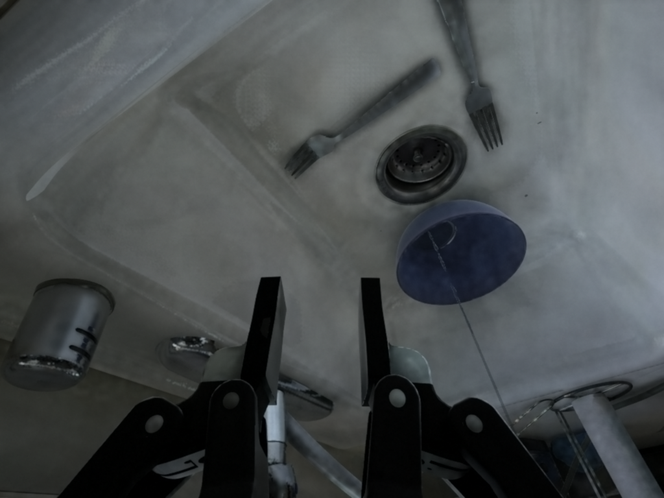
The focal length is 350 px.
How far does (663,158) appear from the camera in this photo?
31.1cm

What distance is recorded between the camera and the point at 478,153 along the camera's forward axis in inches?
16.88

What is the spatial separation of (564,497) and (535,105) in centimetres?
68.4

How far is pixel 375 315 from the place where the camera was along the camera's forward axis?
0.365 feet

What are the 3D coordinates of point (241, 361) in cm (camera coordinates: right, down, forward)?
(-2.7, 3.3, 10.3)

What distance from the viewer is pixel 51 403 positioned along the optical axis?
0.291m

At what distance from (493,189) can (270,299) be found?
43.5 cm

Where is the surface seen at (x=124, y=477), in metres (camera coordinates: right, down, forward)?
(-0.047, 0.051, 0.079)

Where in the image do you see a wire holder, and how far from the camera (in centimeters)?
(563, 409), 60.6 centimeters

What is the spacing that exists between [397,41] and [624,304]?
17.55 inches

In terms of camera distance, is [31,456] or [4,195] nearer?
[4,195]

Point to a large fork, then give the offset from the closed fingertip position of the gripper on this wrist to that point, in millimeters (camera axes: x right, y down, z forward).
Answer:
[478,97], offset (158, -174, 235)

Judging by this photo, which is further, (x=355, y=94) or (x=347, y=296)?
(x=347, y=296)

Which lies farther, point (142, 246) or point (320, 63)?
point (320, 63)

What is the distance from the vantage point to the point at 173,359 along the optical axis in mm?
293

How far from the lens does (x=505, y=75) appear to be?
1.165 ft

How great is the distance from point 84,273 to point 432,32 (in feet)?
1.107

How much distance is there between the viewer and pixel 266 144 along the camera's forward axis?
37.8 cm

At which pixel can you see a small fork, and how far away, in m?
[326, 144], 0.382 m

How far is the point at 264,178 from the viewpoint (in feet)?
1.315

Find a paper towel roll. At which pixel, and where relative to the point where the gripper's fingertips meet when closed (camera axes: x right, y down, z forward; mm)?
(601,418), offset (414, 241, 403)

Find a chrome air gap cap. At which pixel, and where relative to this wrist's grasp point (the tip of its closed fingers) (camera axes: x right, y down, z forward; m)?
(36, 362), offset (-0.153, 0.044, 0.056)
